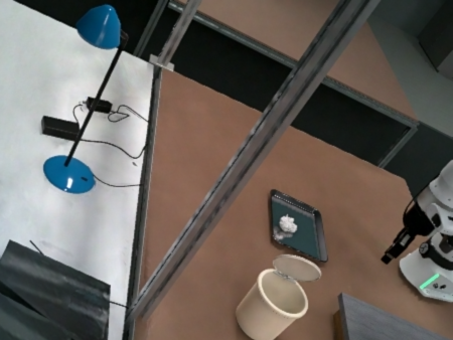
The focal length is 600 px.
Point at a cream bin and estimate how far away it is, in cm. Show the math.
Pixel: (264, 324)
Endpoints: (251, 338), (305, 259)
Apparent size = sqrt((305 - 251)^2 + (338 - 259)^2) = 96 px
Actual size: about 24.6 cm
Depth = focal length * actual size / apparent size = 600 * 24.6 / 96 = 153.8 cm
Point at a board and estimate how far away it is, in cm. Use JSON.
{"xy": [382, 328], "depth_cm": 164.6}
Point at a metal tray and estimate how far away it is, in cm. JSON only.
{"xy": [313, 245], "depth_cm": 191.5}
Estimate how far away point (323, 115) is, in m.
3.417
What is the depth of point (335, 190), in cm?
225.4
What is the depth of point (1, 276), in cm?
123.6
